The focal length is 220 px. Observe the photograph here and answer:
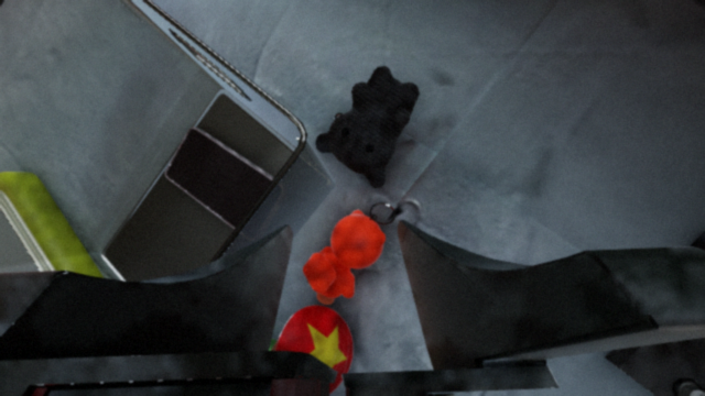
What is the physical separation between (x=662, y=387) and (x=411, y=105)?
0.266m

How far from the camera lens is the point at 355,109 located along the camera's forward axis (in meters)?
0.173

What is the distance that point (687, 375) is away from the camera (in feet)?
0.488

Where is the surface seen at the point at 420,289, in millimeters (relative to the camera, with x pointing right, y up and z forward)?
(34, -47, 110)

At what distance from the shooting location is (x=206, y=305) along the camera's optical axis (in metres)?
0.065

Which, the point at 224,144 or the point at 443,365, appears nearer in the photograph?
the point at 443,365

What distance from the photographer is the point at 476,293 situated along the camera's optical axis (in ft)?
0.203

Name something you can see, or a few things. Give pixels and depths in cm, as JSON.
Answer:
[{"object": "black phone", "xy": [198, 177], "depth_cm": 23.8}, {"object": "black plush animal keychain", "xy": [390, 100], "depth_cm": 16.2}, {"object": "red figure keychain", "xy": [350, 237], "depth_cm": 17.7}]

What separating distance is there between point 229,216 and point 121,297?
203mm

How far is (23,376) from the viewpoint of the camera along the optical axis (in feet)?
0.080

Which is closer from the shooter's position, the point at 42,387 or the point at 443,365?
the point at 42,387

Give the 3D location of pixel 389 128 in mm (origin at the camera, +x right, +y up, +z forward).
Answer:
(29, 54, 168)

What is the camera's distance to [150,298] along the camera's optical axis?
1.89 inches

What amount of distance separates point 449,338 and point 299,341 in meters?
0.140

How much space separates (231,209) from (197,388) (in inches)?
9.08

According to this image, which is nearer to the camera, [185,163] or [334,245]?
[334,245]

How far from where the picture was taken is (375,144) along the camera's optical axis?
168 mm

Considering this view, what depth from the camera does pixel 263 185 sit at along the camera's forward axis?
0.223 meters
